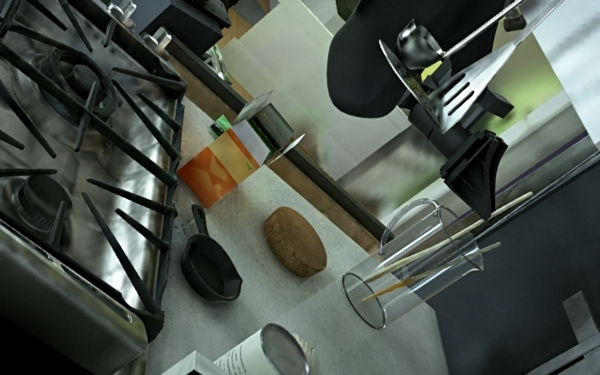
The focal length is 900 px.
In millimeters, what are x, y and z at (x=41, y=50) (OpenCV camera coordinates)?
(-347, -184, 1210)

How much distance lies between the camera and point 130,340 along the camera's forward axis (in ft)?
2.755

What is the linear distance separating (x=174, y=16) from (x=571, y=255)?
809 mm

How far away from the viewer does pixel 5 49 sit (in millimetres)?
1001

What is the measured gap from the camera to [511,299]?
1576 mm

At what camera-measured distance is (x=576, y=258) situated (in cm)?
152.7

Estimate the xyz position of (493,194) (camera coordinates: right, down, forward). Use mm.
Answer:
(296, 10, 1380)

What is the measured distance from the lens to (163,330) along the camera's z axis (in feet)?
3.276

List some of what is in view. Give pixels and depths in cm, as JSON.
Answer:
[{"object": "small black pan", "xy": [208, 279], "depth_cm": 112.9}, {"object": "hanging turner", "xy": [481, 67], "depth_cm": 78.6}, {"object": "hanging ladle", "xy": [423, 48], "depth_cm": 84.1}, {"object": "clear container", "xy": [423, 260], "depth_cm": 136.3}, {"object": "brown round disc", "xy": [294, 251], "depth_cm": 130.5}]

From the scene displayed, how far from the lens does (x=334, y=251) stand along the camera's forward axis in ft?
4.908

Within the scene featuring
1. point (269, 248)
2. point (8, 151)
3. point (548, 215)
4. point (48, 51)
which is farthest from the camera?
point (548, 215)

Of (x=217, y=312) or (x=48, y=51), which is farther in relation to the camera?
(x=48, y=51)

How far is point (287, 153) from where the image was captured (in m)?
1.764

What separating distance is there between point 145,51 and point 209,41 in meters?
0.410

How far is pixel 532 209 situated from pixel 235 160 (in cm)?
70.8

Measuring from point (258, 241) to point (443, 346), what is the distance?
49.6 cm

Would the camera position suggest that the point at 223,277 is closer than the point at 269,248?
Yes

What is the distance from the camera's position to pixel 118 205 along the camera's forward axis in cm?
112.4
